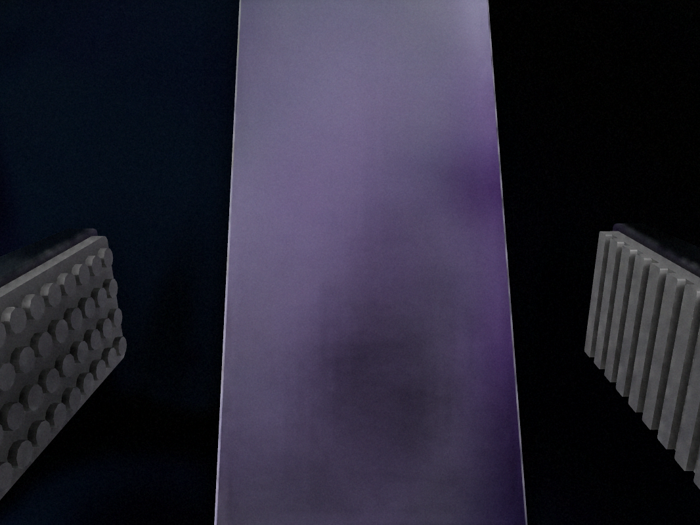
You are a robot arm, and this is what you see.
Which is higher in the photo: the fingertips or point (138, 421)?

the fingertips

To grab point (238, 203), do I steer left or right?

left

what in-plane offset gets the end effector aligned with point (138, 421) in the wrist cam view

left 1.9 inches, down 1.5 inches

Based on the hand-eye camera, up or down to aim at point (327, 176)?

up

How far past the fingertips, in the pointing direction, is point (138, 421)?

0.3 inches

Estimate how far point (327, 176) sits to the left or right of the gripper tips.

left 0.3 inches

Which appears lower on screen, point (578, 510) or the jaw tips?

point (578, 510)

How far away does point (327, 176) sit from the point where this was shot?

4.9 inches

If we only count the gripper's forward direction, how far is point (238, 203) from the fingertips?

0.9 inches

